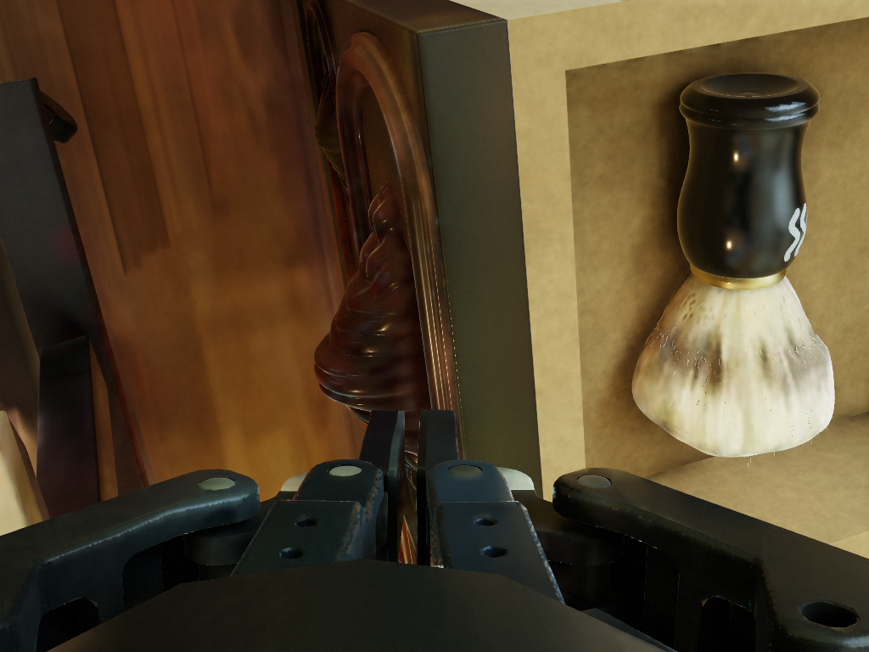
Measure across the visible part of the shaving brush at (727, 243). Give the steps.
Actual size ≈ 10.8 cm
Opposite edges: (721, 73), (735, 456)
Apparent size = √((735 − 721)² + (456 − 73)²) = 383 px
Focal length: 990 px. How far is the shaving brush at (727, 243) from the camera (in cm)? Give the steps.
Distance = focal length × actual size / apparent size = 990 × 10.8 / 383 = 27.9 cm
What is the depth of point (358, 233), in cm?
27.2
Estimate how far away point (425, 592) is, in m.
0.060
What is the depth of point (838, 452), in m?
0.334
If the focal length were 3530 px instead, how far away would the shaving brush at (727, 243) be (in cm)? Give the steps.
Distance = focal length × actual size / apparent size = 3530 × 10.8 / 383 = 99.5 cm
